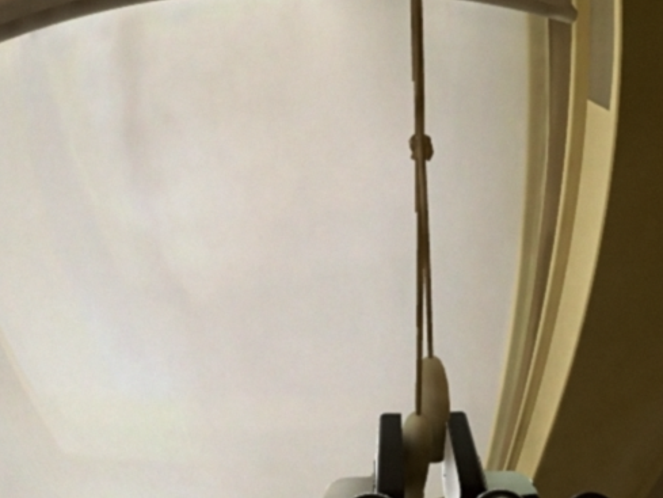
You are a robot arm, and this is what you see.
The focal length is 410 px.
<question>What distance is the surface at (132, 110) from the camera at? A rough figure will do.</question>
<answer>Roughly 0.09 meters.</answer>
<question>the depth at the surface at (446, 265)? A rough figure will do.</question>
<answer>I'd estimate 0.13 meters.</answer>
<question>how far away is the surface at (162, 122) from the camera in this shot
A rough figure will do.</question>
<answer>Around 0.10 meters.</answer>
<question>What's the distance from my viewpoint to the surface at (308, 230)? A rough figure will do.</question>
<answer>Maybe 0.12 meters.</answer>
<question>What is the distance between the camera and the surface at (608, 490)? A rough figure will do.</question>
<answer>The camera is 0.21 meters from the surface at (608, 490).</answer>
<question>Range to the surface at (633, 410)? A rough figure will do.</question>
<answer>Around 0.17 meters.</answer>
